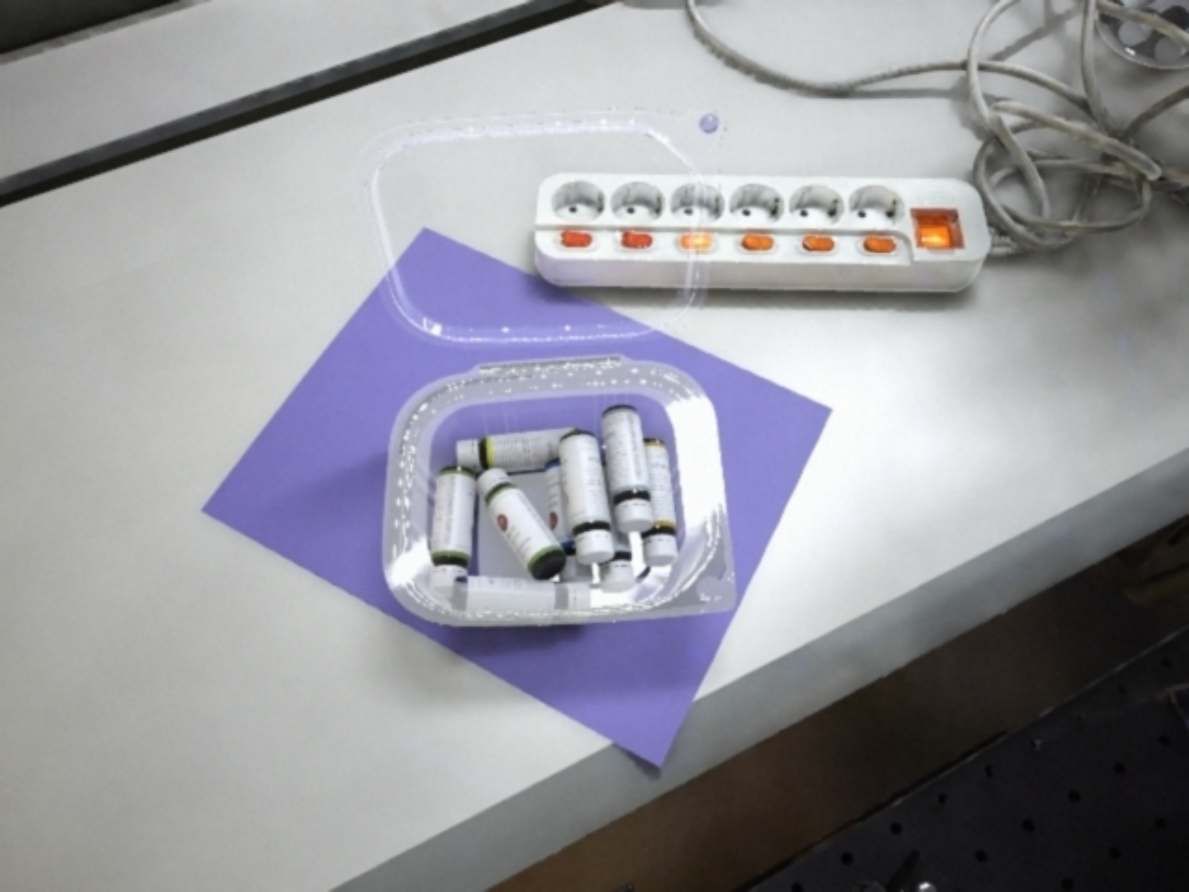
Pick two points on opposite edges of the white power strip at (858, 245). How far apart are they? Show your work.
Real size ≈ 8.1 cm
Edge pixels: (858, 289), (860, 178)
Size in pixels = √((860 − 858)² + (289 − 178)²) = 111 px
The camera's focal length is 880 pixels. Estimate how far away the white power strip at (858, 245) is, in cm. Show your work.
Depth = focal length × real size ÷ size in pixels = 880 × 8.1 ÷ 111 = 64.2 cm
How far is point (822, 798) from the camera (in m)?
1.149
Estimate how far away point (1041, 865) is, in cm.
43.8
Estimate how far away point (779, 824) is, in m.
1.136
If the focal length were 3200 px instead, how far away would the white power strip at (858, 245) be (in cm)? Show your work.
Depth = focal length × real size ÷ size in pixels = 3200 × 8.1 ÷ 111 = 233.5 cm
